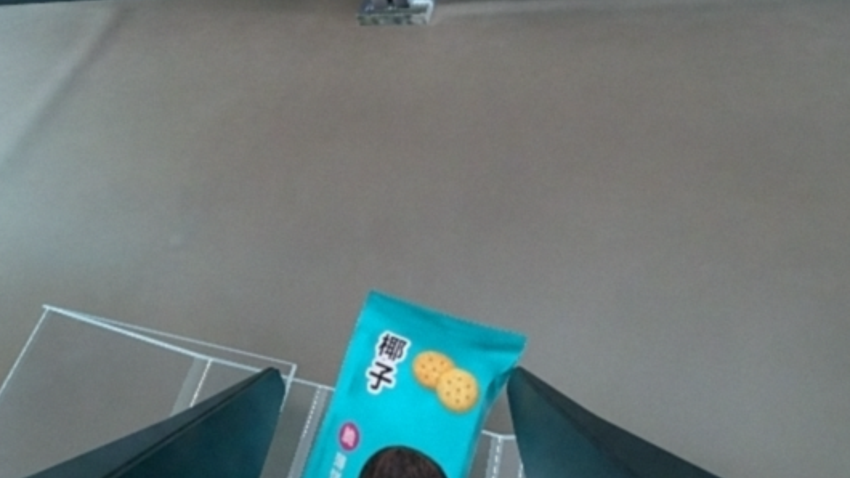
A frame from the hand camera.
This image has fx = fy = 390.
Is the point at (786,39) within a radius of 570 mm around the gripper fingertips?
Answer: Yes.
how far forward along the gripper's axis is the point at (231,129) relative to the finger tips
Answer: 31.0 cm.
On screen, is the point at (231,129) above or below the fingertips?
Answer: Above.
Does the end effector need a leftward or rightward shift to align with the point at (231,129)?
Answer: Left.
